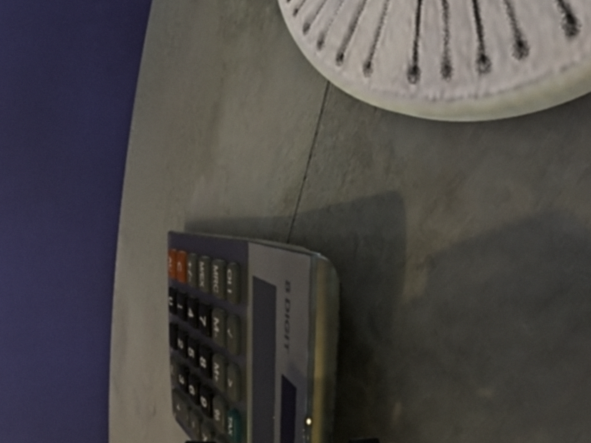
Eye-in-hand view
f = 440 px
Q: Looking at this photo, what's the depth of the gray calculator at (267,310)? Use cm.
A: I'd estimate 12.0 centimeters.
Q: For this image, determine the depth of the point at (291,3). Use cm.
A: The point at (291,3) sits about 8.9 centimeters away.
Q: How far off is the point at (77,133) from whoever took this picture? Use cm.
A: It's roughly 31.5 centimeters from the lens.
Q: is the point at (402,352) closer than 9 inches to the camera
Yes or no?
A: yes
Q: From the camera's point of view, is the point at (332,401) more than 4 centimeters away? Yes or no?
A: yes
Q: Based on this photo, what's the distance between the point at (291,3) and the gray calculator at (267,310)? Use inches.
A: I'd say 3.1 inches.
